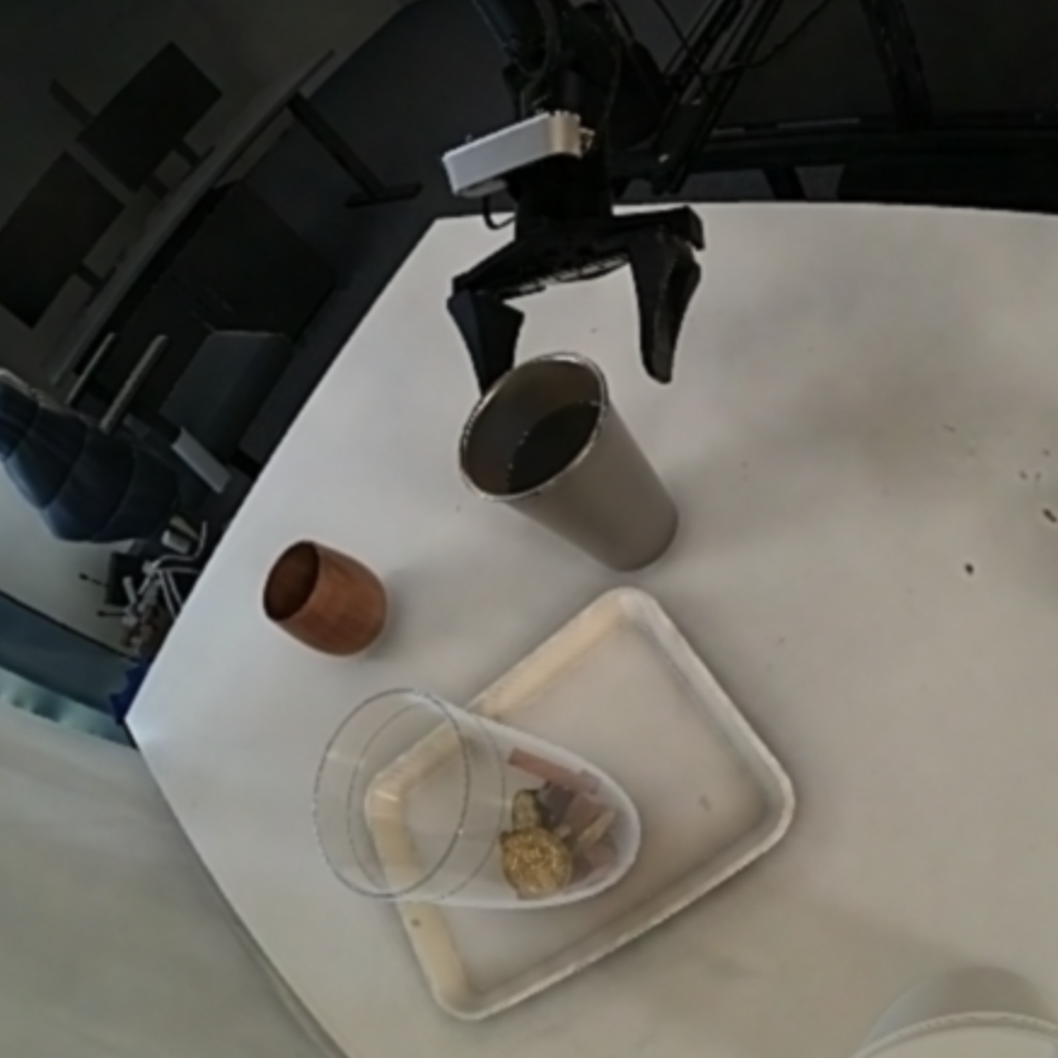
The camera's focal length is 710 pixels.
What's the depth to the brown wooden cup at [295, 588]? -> 50.6cm
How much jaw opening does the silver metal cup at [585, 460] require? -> 7.5cm
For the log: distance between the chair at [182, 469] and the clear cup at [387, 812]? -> 145.8cm
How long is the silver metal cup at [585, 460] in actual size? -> 13.3cm
